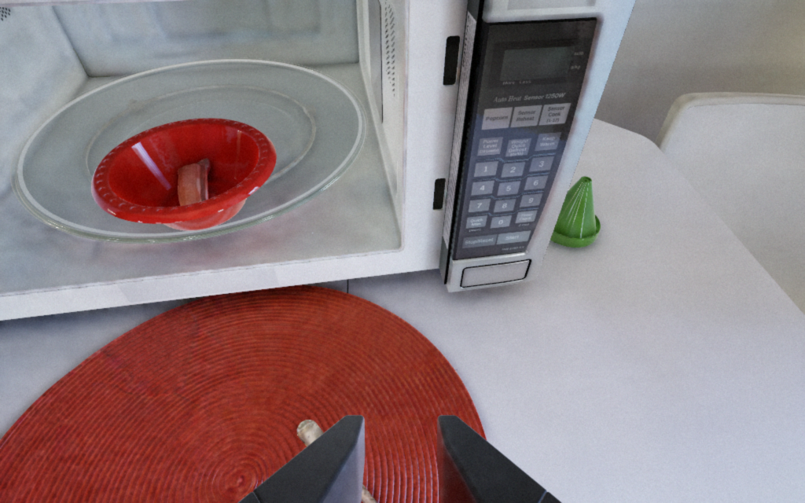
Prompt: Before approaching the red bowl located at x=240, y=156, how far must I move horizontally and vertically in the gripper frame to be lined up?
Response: left: 156 mm / up: 83 mm

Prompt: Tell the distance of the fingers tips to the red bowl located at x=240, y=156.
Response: 385 mm

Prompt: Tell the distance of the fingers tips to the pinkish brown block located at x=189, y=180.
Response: 382 mm

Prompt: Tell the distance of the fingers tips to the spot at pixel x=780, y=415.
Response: 417 mm

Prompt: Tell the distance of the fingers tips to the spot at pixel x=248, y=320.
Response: 348 mm

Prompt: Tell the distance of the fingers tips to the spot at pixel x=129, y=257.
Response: 387 mm

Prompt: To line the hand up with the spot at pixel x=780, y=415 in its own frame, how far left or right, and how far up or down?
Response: right: 310 mm / down: 132 mm

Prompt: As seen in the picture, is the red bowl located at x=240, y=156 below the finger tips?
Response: no

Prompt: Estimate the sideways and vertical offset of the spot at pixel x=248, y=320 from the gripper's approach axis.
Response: left: 145 mm / down: 70 mm

